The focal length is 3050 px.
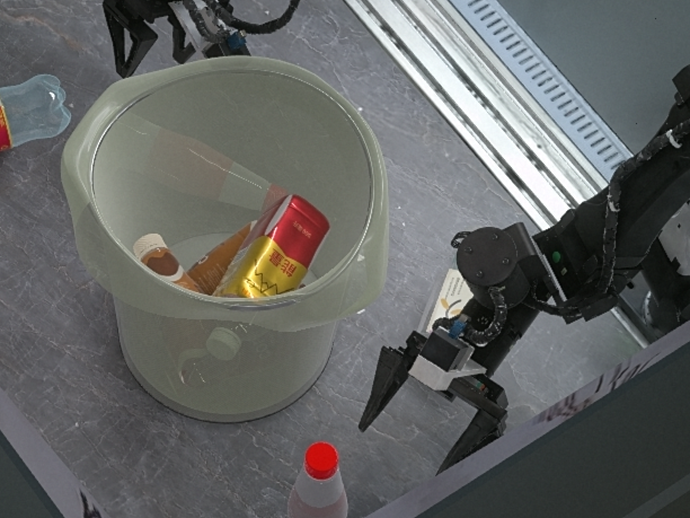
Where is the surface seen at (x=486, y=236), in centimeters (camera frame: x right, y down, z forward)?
(12.8, -2.0, 276.7)

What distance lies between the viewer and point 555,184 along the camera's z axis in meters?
3.123

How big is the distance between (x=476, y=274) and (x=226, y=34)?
1.204ft

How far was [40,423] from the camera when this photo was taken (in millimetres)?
2956

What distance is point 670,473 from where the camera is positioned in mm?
2133

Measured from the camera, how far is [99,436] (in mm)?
2952

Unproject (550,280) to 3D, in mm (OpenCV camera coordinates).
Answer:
(187, 20, 2788)

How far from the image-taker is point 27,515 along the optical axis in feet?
6.347

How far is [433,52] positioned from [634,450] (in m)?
1.201

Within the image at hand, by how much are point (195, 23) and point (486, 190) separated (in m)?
0.384

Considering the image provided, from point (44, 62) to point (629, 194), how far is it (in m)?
0.715

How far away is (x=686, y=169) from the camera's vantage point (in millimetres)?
2705

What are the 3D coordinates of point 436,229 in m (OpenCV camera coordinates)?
(0.093, -0.030, 3.083)

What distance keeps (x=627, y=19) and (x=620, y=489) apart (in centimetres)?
119.9

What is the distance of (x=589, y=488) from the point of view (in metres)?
2.041

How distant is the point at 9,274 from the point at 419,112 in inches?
18.07

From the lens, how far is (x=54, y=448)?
9.656 feet

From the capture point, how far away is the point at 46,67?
3.159m
